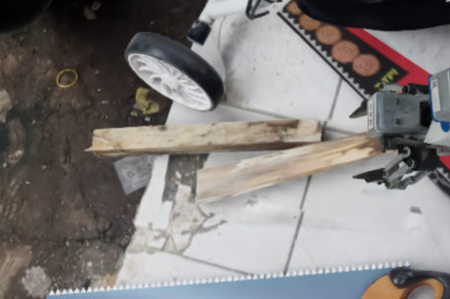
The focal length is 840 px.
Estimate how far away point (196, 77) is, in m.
0.956
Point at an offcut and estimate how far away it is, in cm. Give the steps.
Location: (337, 152)
Edges: (290, 148), (297, 177)
Span in the image = √((297 - 290)² + (177 - 148)²) = 30 px
True span ≈ 3.6 cm
Depth = focal length × true span / span in the image = 840 × 3.6 / 30 = 100.8 cm
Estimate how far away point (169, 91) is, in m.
1.060
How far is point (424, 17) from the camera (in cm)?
97.8
